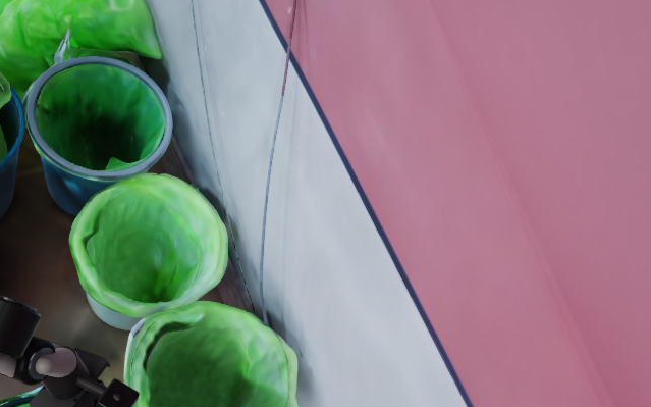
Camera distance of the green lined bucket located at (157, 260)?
142 cm

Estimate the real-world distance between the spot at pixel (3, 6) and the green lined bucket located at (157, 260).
66 cm

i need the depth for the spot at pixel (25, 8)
131 cm

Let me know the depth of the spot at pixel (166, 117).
129 cm

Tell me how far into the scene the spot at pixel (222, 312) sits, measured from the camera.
116 cm

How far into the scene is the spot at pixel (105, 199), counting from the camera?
120 cm

